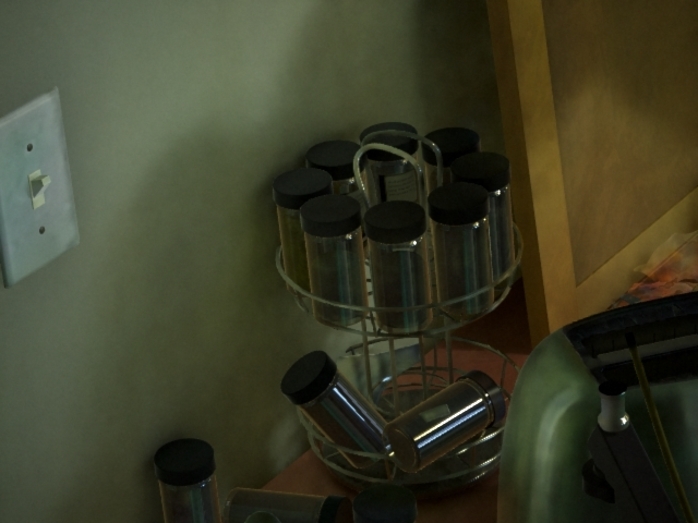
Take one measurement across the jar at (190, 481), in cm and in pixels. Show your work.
True size ≈ 4.0 cm
Opposite edges: (159, 484), (215, 479)
Size in the image = √((215 - 159)² + (484 - 479)²) = 56 px
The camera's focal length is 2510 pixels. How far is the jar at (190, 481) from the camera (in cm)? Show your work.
Depth = focal length × true size / size in the image = 2510 × 4.0 / 56 = 179.3 cm
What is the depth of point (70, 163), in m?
1.648
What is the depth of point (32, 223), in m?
1.623
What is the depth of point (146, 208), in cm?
172.4
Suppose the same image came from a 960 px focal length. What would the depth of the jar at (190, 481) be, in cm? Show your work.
Depth = focal length × true size / size in the image = 960 × 4.0 / 56 = 68.6 cm
